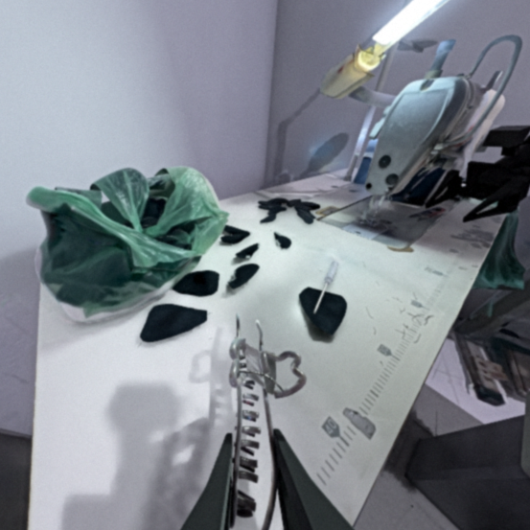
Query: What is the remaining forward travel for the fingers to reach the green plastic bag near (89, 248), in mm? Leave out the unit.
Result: 111
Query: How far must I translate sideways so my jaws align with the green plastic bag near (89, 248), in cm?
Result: left: 16.5
